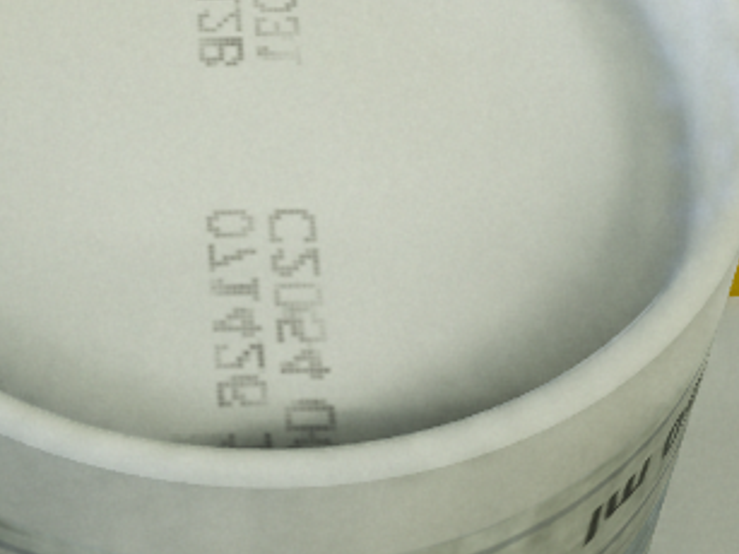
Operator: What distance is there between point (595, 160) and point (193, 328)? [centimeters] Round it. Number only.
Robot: 3
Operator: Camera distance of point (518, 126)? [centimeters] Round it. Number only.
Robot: 11
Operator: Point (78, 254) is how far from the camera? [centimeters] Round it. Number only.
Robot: 10
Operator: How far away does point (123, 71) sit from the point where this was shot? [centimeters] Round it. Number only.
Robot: 10
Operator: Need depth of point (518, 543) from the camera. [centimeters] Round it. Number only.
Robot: 9
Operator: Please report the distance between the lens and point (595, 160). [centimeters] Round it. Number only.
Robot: 10
